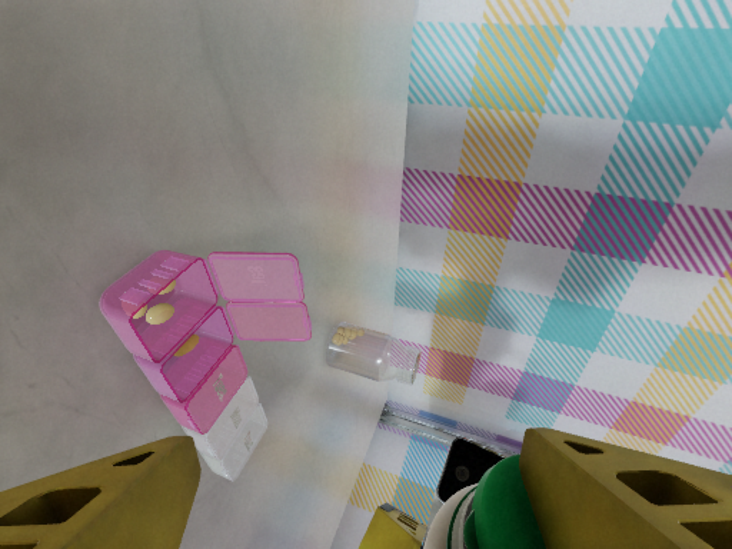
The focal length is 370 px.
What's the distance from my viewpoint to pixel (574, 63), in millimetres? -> 403 mm
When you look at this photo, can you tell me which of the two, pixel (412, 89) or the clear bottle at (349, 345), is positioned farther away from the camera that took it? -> pixel (412, 89)
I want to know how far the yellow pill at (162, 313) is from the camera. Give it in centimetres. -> 15.5 cm
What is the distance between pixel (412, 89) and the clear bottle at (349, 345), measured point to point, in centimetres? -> 33.5 cm
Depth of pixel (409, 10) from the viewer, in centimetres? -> 40.3 cm
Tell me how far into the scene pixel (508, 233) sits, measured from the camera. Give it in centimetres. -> 53.7 cm
